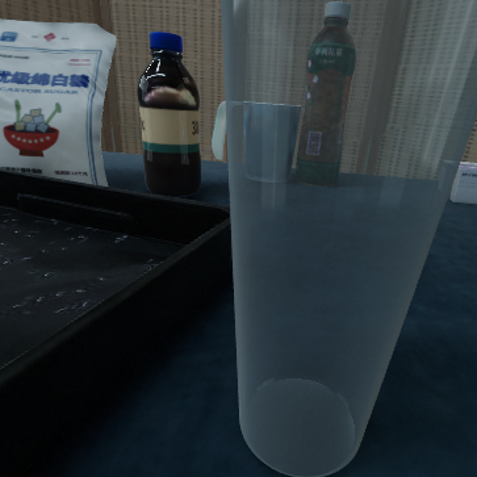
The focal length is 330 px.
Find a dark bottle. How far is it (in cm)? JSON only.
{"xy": [162, 99], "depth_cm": 30.9}
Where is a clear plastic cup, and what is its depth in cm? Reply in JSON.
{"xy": [351, 111], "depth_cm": 5.0}
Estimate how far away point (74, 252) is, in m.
0.210
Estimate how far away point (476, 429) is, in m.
0.118
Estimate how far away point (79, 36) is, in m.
0.352
